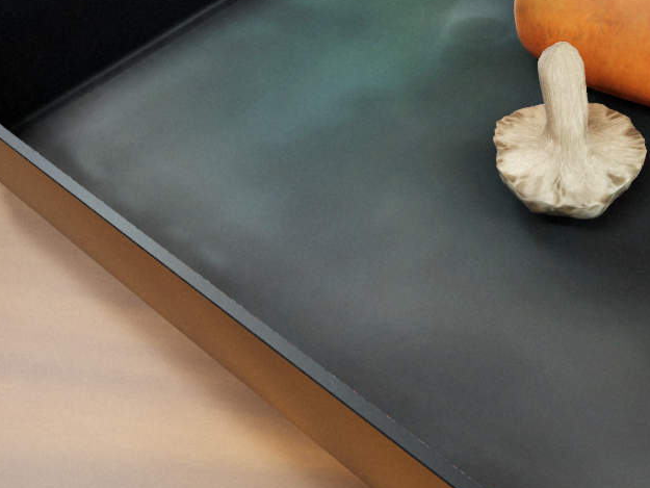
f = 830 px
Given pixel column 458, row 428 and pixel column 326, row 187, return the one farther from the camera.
pixel column 326, row 187
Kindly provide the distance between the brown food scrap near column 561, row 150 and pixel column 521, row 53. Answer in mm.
58
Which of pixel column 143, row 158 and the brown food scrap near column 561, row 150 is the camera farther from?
pixel column 143, row 158
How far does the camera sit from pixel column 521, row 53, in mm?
230
